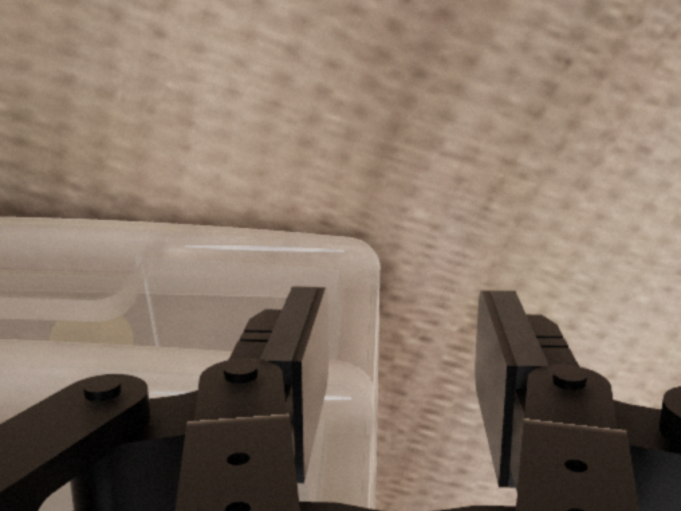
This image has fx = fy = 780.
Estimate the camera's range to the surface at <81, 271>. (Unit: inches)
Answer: Approximately 9.8 inches.
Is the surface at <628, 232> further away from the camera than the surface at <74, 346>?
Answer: Yes
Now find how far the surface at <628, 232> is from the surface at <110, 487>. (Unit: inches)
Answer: I get 7.0 inches.
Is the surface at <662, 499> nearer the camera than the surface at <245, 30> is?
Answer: Yes
